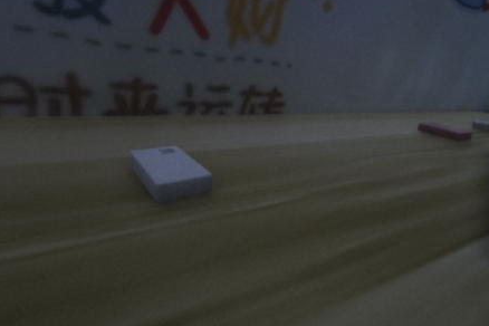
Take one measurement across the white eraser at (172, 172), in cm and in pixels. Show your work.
Physical size ~ 3.0 cm
Opposite edges: (138, 177), (205, 169)
Size in pixels = sqrt((205 - 138)**2 + (177 - 169)**2) = 67 px
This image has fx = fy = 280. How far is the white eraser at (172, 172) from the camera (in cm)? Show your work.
Distance = focal length * physical size / size in pixels = 280 * 3.0 / 67 = 12.5 cm
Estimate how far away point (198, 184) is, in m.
0.118
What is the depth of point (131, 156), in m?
0.136
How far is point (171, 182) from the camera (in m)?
0.110
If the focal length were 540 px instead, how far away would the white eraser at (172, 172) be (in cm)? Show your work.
Distance = focal length * physical size / size in pixels = 540 * 3.0 / 67 = 24.2 cm
